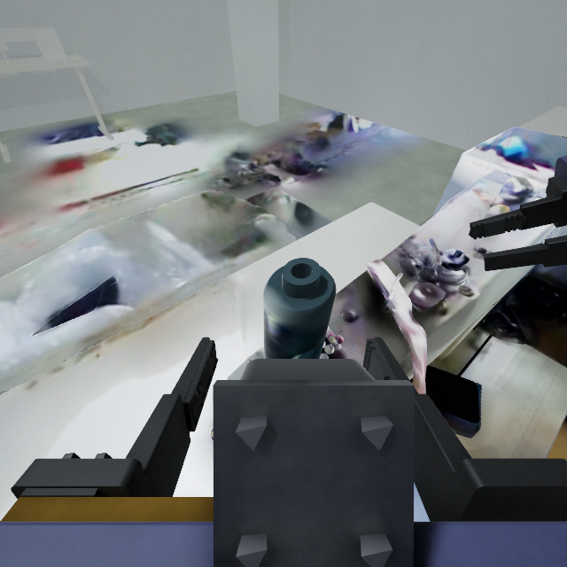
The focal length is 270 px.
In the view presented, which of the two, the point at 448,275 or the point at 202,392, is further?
the point at 448,275

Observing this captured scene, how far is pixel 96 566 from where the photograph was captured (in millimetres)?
44

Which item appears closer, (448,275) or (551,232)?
(448,275)

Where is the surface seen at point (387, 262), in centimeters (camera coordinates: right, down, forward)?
(10.5, -2.1, 26.8)

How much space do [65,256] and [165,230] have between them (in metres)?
0.26

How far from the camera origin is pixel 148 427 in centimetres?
7.8

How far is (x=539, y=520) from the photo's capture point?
0.212ft

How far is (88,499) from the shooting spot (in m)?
0.06

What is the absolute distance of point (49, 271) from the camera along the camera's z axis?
67.7 centimetres

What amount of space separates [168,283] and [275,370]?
2.235 feet

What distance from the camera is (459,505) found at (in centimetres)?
6.5

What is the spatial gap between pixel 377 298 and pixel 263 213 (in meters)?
0.68

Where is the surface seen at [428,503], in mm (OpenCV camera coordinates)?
(43, 65, 79)

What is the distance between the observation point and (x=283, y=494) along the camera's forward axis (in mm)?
36

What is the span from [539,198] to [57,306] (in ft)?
3.03

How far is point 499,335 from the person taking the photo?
1.582ft

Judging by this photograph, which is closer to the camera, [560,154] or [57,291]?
[57,291]
